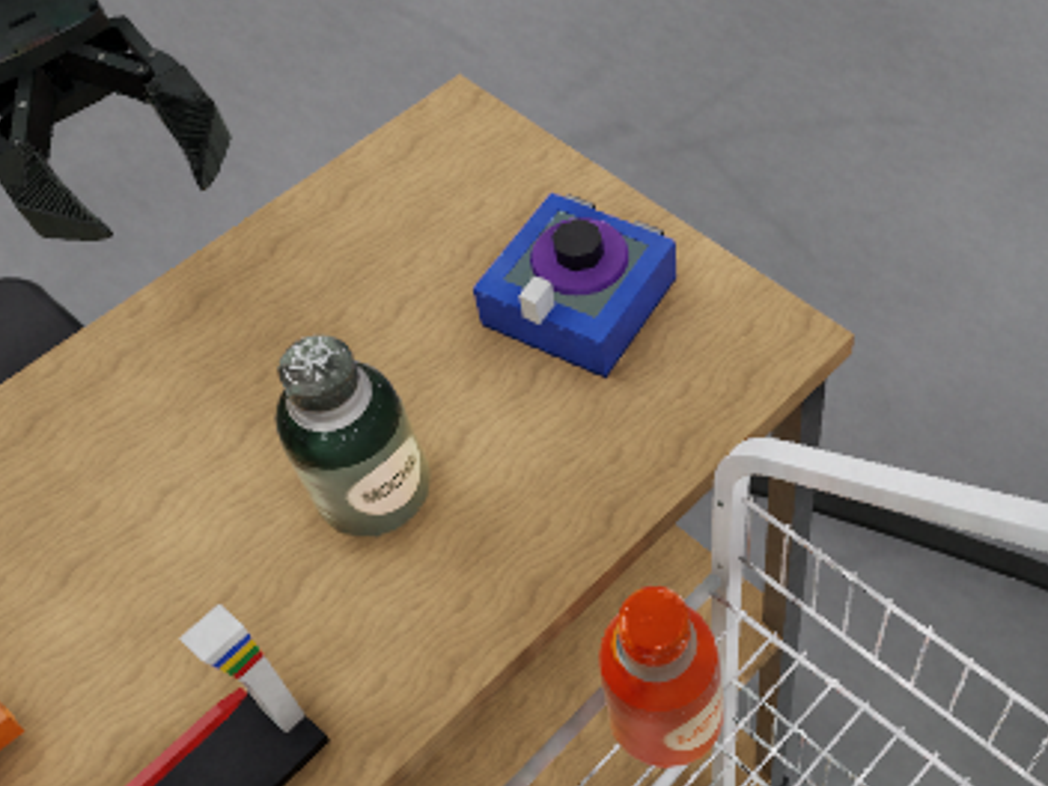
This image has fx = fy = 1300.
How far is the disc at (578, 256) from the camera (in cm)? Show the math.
Real size: about 6.2 cm
Edge pixels: (529, 256), (628, 256)
Size in the image = 628 - 529 = 99 px
Depth = focal length * real size / size in the image = 1300 * 6.2 / 99 = 81.4 cm
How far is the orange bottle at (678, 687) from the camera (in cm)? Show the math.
Real size: about 6.4 cm
Edge pixels: (604, 694), (723, 684)
Size in the image = sqrt((723 - 604)^2 + (694 - 684)^2) = 119 px
Depth = focal length * real size / size in the image = 1300 * 6.4 / 119 = 69.9 cm
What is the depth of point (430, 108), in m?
0.967
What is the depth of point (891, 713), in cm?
166.1
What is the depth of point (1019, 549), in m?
1.795
